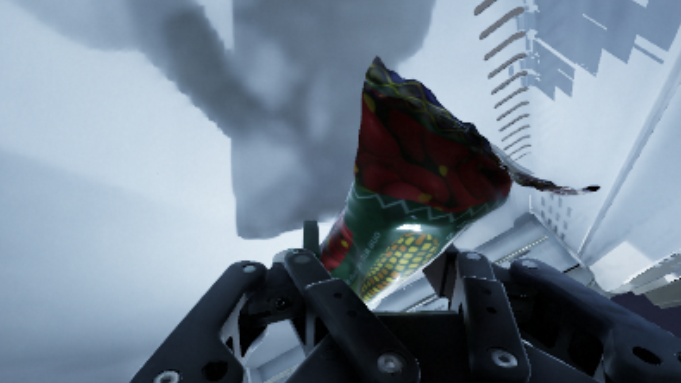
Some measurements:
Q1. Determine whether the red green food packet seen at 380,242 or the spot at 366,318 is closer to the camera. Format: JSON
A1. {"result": "spot at 366,318"}

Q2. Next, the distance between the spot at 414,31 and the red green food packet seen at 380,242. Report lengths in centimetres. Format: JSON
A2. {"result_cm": 9.7}

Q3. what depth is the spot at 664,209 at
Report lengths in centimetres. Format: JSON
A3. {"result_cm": 18.6}

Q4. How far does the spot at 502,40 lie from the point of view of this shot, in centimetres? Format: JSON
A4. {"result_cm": 18.1}

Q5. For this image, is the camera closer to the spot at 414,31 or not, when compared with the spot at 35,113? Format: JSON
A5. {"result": false}

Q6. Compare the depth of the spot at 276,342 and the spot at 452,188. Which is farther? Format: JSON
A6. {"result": "spot at 276,342"}

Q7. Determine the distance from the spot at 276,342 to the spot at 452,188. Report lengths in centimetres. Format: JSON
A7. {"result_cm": 47.9}

